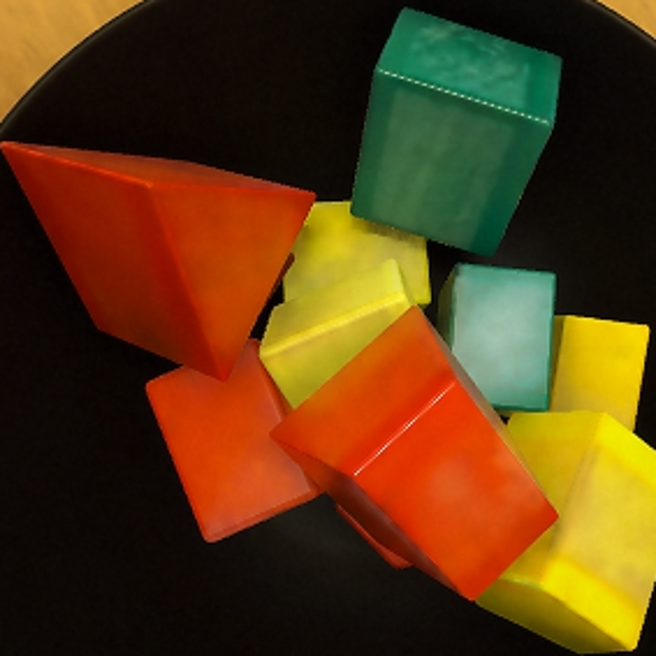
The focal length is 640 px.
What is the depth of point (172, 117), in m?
0.148
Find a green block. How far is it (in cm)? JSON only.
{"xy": [455, 124], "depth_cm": 13.2}
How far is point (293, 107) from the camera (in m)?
0.162
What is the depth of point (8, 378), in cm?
13.4
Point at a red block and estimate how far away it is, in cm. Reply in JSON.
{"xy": [448, 497], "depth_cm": 11.1}
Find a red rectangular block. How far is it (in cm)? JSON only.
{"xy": [212, 436], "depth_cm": 13.8}
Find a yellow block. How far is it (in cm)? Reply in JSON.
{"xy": [580, 582], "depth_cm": 12.1}
